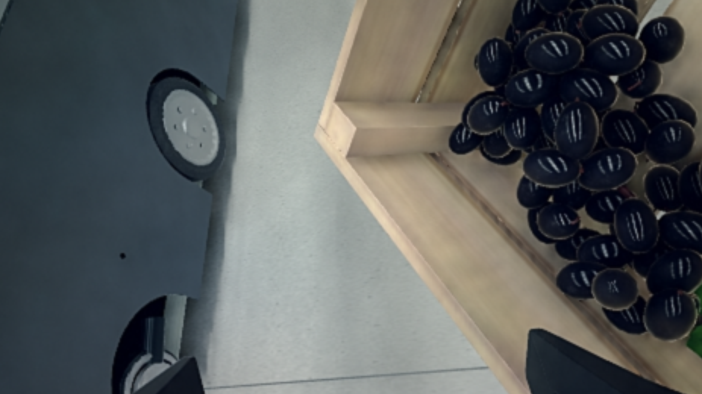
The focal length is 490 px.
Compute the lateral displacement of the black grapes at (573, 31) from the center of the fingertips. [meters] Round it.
Approximately 0.12 meters to the right.
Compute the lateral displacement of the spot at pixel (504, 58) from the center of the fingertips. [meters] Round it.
Approximately 0.08 meters to the right.
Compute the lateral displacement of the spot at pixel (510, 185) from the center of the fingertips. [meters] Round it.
Approximately 0.10 meters to the right.
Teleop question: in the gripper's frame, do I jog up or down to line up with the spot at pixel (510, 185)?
Move the gripper down.
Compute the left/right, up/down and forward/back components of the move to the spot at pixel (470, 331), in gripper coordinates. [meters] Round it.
It's 0.05 meters to the right, 0.05 meters down and 0.08 meters forward in the gripper's frame.
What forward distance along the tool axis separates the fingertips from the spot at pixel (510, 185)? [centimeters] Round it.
Roughly 20 centimeters ahead of the tips.
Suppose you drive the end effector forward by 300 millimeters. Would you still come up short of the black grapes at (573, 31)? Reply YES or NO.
NO.
